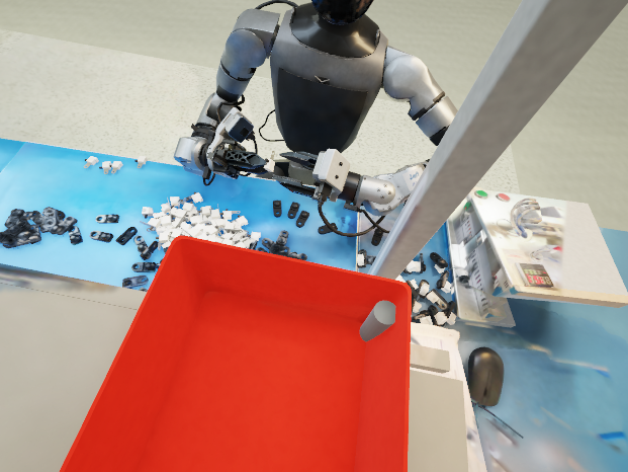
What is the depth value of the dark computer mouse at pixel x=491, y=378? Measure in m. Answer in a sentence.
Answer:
That's 0.528 m.
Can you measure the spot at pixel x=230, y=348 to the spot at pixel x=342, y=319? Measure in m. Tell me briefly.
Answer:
Best guess: 0.130 m.
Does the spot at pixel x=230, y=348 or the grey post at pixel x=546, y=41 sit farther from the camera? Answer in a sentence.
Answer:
The spot at pixel x=230, y=348 is the more distant one.
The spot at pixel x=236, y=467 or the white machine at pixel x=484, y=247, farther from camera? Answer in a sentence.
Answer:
The more distant is the white machine at pixel x=484, y=247.
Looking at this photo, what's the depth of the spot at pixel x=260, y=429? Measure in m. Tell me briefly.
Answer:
0.299 m or so.
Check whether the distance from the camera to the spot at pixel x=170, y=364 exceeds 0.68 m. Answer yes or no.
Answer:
no
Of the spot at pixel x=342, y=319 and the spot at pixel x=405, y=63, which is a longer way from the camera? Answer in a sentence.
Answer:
That would be the spot at pixel x=405, y=63.
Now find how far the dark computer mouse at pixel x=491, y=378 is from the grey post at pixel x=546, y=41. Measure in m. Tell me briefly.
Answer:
About 0.522 m, straight-line.
